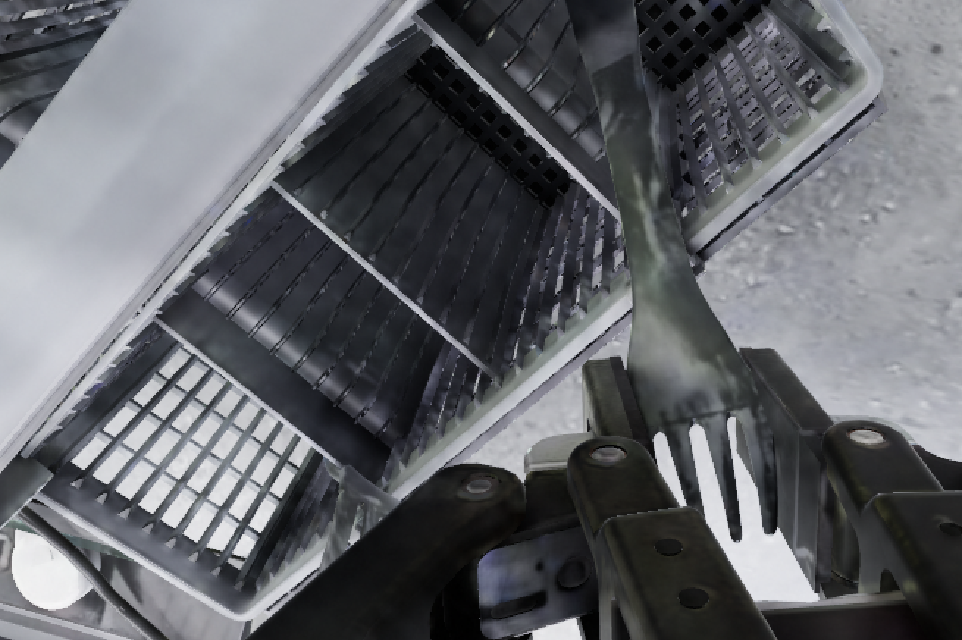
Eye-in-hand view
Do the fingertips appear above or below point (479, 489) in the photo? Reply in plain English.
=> In the photo, the fingertips are above point (479, 489).
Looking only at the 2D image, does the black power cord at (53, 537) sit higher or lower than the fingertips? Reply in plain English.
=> In the 2D image, the black power cord at (53, 537) appears lower than the fingertips.
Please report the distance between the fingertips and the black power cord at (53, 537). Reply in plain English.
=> Approximately 33.9 cm.
